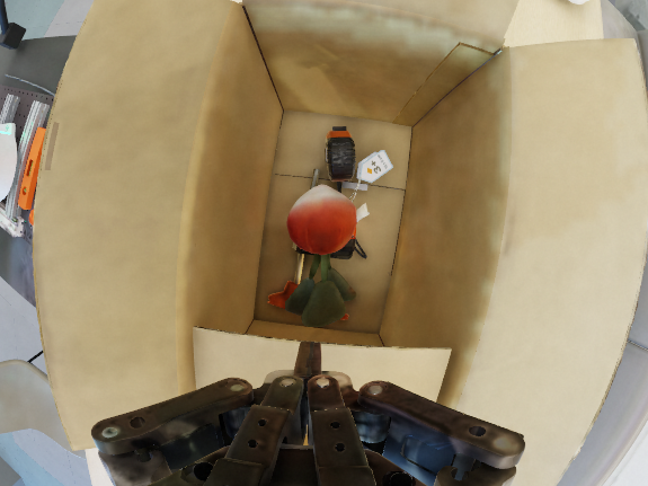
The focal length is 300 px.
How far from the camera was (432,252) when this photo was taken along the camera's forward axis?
291 millimetres

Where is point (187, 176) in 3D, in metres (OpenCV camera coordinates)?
(-0.084, -0.041, 0.168)

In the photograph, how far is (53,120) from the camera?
0.104m

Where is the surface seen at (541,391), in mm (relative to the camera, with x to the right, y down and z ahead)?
(140, 94, 139)

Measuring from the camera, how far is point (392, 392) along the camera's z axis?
8.9 cm

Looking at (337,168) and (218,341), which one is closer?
(218,341)

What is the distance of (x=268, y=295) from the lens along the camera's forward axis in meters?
0.436

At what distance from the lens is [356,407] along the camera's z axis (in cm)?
9.1

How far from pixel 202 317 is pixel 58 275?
117 millimetres

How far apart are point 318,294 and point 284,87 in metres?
0.267

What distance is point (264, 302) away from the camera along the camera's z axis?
0.446 metres

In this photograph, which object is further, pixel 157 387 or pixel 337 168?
pixel 337 168

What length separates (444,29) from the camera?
16.9 centimetres

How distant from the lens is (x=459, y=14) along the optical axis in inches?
6.10

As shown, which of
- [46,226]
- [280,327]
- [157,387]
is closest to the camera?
[46,226]

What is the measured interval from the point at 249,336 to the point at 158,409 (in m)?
0.125

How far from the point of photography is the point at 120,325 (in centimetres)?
14.8

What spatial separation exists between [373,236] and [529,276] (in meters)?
0.286

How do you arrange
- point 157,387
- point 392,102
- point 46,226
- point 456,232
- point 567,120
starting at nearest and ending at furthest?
point 46,226, point 567,120, point 157,387, point 456,232, point 392,102

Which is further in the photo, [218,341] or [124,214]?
[218,341]

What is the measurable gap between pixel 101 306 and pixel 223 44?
0.183m

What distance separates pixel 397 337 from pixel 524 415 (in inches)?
8.58

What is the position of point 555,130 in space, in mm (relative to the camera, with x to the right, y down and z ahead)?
(149, -74, 144)
